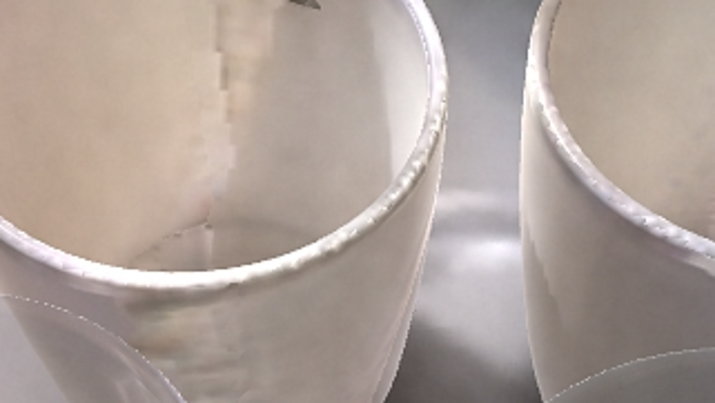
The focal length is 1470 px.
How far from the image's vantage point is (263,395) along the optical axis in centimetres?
23.9

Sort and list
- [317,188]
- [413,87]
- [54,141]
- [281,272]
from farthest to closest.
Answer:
[317,188] → [54,141] → [413,87] → [281,272]

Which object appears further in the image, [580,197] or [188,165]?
[188,165]

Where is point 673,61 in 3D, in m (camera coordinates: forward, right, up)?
(0.275, 0.058, 0.026)

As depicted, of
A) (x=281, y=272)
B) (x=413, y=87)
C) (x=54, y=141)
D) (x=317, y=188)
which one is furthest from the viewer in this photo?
(x=317, y=188)

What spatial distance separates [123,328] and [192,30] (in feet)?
0.258

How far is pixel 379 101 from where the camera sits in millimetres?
271

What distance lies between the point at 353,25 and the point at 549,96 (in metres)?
0.056

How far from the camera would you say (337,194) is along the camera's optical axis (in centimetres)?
30.0

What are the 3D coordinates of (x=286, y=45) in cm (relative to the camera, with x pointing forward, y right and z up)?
(27.9, -1.4, 3.0)

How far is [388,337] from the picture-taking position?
0.253 m

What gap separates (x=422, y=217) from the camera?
0.234 meters

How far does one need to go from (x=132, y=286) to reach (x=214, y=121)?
9.1 centimetres

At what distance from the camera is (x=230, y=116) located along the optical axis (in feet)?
0.969

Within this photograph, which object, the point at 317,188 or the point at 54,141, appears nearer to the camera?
the point at 54,141

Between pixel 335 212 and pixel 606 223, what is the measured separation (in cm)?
10.0

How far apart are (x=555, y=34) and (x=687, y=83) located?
0.054 metres

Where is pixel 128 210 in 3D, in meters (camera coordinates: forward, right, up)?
(0.302, -0.048, -0.002)

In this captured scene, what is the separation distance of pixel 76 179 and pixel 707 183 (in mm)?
126

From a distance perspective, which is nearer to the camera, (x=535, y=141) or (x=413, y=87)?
(x=535, y=141)

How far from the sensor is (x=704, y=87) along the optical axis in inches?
11.10

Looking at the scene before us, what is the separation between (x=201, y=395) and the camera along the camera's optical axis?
0.773ft

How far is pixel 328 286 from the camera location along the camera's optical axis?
0.220 metres
